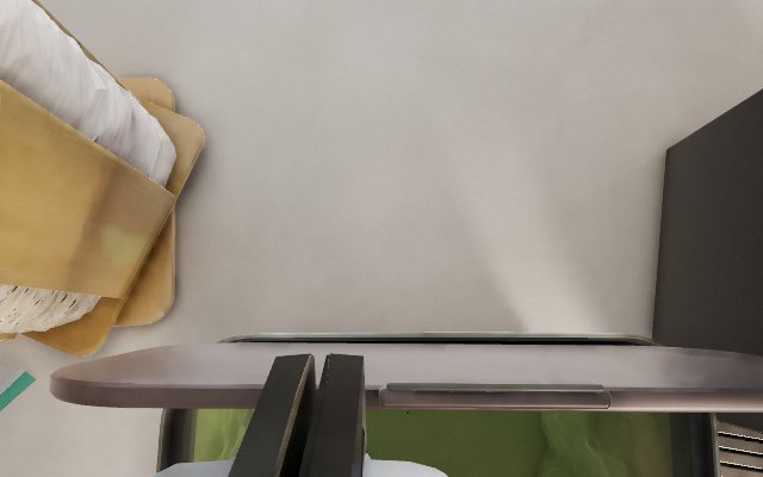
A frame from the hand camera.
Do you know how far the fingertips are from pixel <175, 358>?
102 mm
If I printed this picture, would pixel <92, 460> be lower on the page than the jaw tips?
yes
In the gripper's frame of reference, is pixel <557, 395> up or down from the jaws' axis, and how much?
down 12 mm
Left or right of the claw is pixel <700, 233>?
right
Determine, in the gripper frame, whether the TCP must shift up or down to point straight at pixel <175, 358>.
down
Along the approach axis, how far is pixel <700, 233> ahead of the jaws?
312 mm
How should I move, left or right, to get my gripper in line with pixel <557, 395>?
right
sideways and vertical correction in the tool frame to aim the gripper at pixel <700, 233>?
right 256 mm and down 47 mm
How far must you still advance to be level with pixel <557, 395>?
22 mm
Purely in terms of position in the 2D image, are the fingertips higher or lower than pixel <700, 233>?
lower
